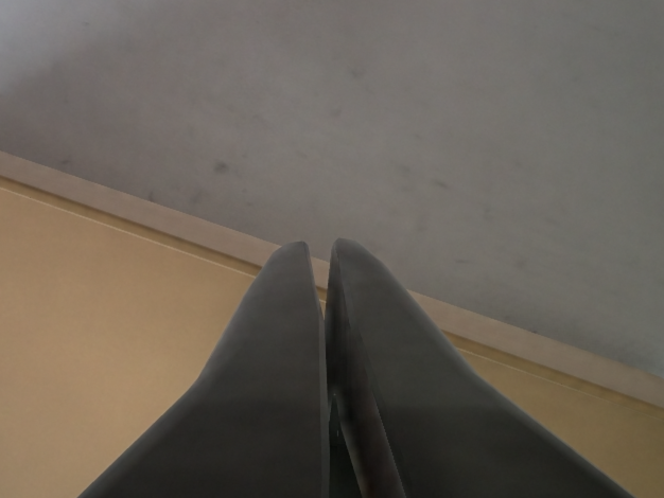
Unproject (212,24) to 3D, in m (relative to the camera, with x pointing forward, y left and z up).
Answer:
(0.297, 0.036, 0.068)

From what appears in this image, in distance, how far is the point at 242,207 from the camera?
29.8 cm

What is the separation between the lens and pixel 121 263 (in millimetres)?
135

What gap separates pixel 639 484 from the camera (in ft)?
0.456

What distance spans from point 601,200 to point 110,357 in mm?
205

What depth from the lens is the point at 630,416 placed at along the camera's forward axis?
0.139 metres

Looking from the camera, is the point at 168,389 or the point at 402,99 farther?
the point at 402,99

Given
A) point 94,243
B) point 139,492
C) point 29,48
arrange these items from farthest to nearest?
point 29,48
point 94,243
point 139,492

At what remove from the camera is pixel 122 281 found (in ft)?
0.442

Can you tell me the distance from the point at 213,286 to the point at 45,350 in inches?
0.97

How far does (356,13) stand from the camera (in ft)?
0.983

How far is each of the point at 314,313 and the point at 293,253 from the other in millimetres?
16

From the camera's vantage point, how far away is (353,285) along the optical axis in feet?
0.247

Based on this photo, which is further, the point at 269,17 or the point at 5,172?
the point at 269,17

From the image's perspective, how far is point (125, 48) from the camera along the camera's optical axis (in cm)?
29.6

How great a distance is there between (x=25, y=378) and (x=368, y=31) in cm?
19.3

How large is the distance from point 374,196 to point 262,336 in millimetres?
239

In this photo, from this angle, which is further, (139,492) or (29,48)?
(29,48)

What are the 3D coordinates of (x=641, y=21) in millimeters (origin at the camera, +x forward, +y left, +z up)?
(304, -93, 68)

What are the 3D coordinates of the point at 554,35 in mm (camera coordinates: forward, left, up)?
(303, -67, 64)

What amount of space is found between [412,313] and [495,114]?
0.241 m

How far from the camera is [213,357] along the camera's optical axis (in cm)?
6.2

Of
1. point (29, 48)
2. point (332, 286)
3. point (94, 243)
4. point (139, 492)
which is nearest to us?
point (139, 492)
